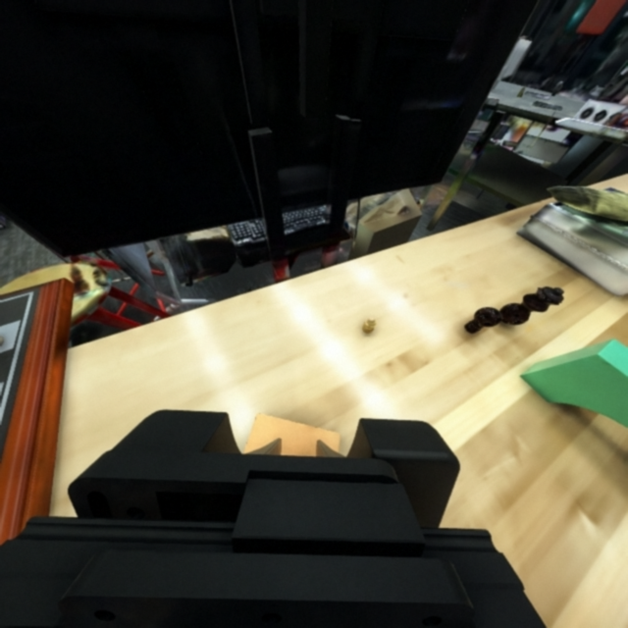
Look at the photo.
- lens-to-green arch block at [599, 382] distance (mm): 178
- the point at [570, 436] depth estimate (mm): 201
- the point at [338, 340]/the point at [311, 224] farther from lens: point at [311, 224]
- the point at [60, 302] vs the point at [317, 432] closest: point at [317, 432]
- distance from camera to the point at [560, 509] (mm): 168
